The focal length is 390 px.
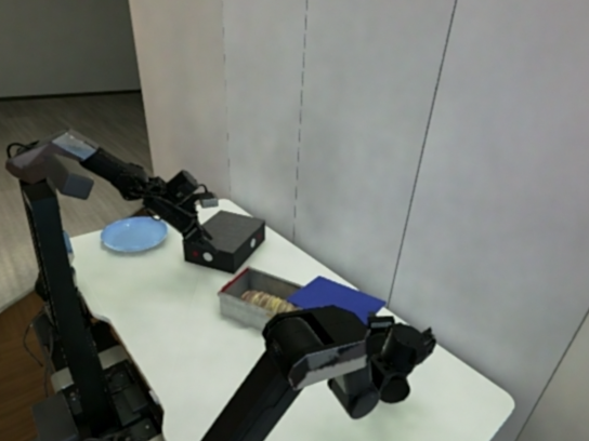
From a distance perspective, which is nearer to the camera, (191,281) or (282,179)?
(191,281)

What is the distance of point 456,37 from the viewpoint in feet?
2.321

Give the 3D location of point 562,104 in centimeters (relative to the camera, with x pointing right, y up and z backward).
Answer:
(42.9, 18.5, -60.2)

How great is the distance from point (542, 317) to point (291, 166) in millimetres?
769

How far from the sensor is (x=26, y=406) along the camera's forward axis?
1566 mm

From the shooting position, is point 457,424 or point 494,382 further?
point 494,382

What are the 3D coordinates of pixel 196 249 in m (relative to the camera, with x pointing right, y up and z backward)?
(-0.276, -0.085, -1.133)

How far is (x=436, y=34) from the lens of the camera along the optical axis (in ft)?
2.411

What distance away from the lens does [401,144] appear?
0.862 m

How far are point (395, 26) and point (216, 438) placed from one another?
2.633ft

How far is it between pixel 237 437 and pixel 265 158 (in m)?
0.946

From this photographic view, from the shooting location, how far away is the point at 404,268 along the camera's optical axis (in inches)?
37.34

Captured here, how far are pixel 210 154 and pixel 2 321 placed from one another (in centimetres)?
136.3

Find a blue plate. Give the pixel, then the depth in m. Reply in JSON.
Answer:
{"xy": [118, 239], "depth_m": 1.257}

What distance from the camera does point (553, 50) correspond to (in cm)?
59.4

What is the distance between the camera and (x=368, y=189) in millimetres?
974

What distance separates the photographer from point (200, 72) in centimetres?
151.5

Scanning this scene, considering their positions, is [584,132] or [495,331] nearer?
[584,132]
